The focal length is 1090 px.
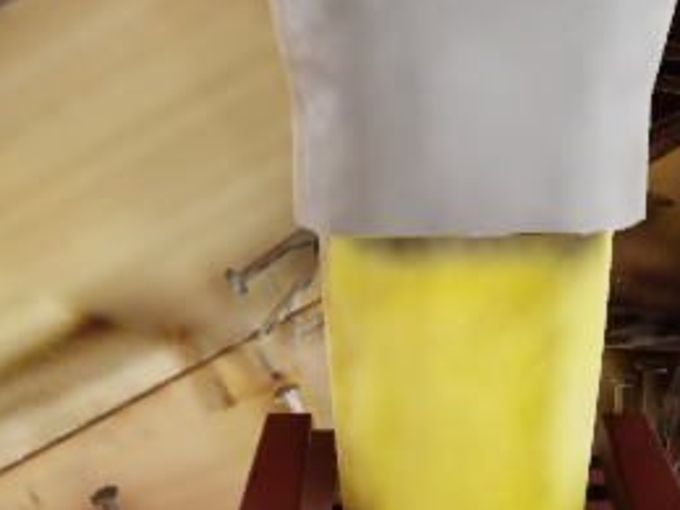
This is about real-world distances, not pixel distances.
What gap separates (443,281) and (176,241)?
5.27 inches

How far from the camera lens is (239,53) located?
0.192 metres

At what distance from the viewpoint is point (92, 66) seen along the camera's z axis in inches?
7.62

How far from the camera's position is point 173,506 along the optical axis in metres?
0.216

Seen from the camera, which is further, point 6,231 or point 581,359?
point 6,231

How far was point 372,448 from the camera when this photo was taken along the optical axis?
0.257ft

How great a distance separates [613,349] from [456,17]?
0.144 metres

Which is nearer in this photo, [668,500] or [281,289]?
[668,500]

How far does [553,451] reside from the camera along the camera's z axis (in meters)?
0.077

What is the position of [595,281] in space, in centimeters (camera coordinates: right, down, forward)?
(1.8, 0.2, 7.5)

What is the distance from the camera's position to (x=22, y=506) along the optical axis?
0.217 metres

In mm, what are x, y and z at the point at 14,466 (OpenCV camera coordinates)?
(-63, 41, 216)

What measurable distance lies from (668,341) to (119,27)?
11.1 centimetres

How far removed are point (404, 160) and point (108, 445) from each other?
0.158 metres

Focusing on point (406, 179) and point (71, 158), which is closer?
point (406, 179)

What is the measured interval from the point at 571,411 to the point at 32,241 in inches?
5.74

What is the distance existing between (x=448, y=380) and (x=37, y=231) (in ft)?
0.466

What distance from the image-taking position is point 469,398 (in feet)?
0.248

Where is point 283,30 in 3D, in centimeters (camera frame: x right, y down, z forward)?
(-0.3, -1.4, 6.8)

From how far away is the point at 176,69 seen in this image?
0.193 m

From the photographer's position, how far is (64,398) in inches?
8.30
